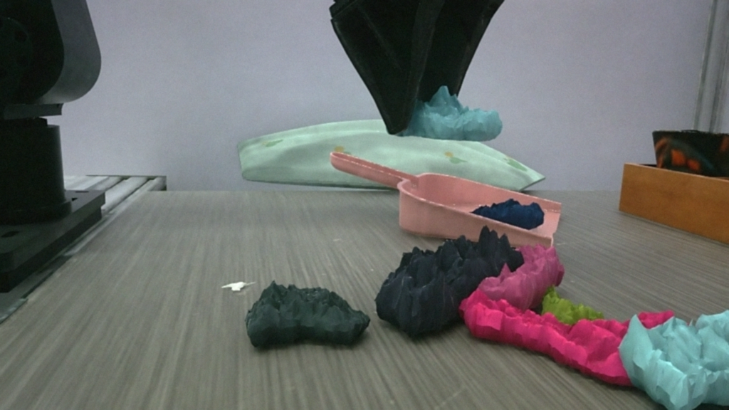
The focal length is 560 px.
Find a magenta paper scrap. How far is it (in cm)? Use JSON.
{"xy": [539, 332], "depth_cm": 22.8}
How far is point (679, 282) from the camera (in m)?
0.33
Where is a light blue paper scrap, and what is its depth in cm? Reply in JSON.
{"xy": [441, 107], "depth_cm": 35.1}
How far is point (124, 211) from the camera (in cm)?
48.6
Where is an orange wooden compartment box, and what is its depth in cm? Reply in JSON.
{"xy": [685, 193], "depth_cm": 46.9}
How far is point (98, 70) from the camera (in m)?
0.38
